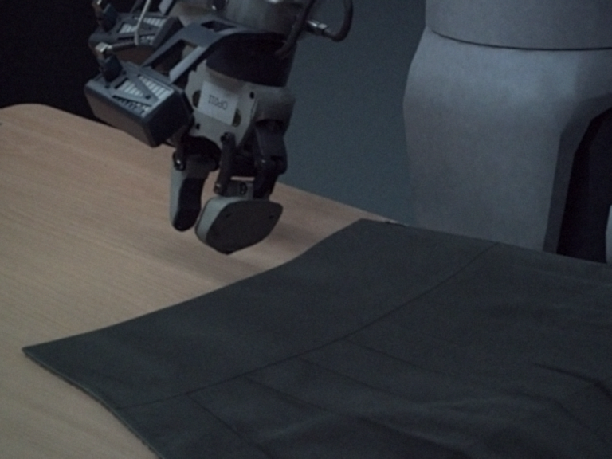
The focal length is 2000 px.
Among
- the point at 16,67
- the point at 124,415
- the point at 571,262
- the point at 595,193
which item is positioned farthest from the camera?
the point at 16,67

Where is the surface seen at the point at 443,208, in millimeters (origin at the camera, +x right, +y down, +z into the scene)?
(117, -18, 1704)

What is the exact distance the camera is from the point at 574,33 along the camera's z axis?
1.618 m

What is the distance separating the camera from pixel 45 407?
1297 mm

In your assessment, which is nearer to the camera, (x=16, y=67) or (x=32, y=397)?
(x=32, y=397)

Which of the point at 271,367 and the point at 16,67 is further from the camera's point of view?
the point at 16,67

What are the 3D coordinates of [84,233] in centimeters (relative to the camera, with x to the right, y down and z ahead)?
(-17.6, 0.3, 158.9)

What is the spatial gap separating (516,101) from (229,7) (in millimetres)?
394

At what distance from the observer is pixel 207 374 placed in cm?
133.5

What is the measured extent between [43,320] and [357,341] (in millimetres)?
226

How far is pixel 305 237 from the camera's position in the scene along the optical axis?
1593 millimetres

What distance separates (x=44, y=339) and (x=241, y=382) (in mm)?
158

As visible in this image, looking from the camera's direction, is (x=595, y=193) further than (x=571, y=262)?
Yes

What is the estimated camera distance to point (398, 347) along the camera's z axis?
1.384m

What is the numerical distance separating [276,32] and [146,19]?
0.567ft

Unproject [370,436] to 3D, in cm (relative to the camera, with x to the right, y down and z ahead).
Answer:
(4.1, 12.9, 124.8)

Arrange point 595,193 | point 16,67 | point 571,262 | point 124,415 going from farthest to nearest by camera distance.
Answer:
point 16,67 > point 595,193 > point 571,262 > point 124,415

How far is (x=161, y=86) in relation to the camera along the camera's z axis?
125.2 centimetres

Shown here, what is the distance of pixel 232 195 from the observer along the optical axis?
52.38 inches

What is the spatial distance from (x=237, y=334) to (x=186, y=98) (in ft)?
0.702

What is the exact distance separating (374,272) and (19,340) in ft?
0.923

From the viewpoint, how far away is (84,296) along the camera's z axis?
1470 mm

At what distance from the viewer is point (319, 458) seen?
1.217 m
